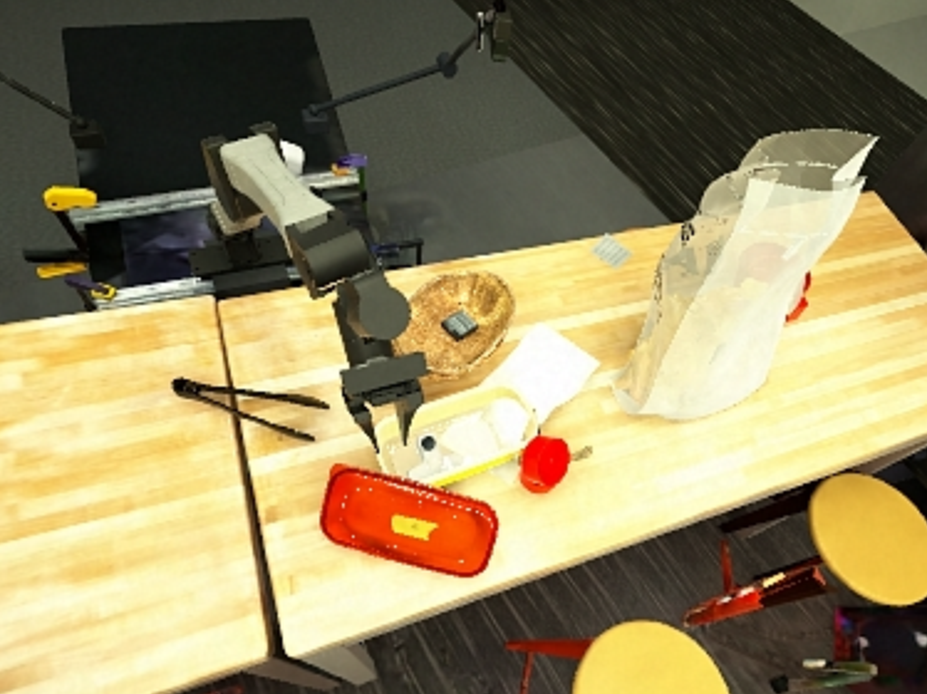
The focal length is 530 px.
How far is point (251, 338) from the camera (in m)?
0.874
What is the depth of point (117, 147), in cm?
128.1
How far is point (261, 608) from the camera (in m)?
0.691
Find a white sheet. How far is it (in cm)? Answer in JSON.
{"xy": [546, 365], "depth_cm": 93.4}
